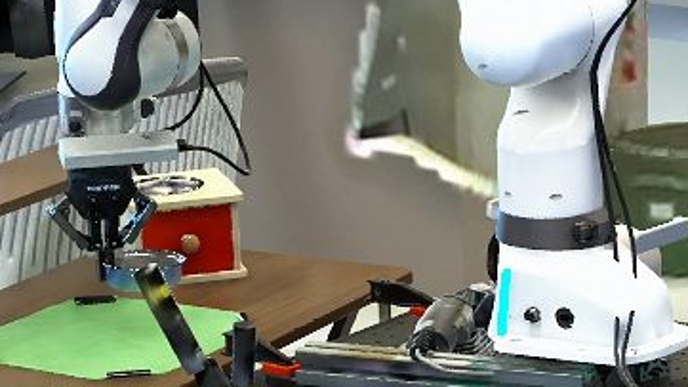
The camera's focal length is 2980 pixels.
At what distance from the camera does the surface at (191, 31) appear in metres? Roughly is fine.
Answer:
About 3.4 meters.
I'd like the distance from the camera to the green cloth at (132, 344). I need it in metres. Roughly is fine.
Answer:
About 3.5 meters.
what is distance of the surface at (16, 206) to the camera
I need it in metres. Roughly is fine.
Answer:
About 3.7 meters.
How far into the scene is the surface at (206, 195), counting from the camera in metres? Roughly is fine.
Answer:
About 3.7 meters.
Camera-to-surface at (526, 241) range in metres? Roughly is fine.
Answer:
About 3.1 meters.
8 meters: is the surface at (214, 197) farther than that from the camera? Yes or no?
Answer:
No.
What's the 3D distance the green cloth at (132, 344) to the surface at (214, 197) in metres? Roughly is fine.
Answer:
About 0.3 meters.
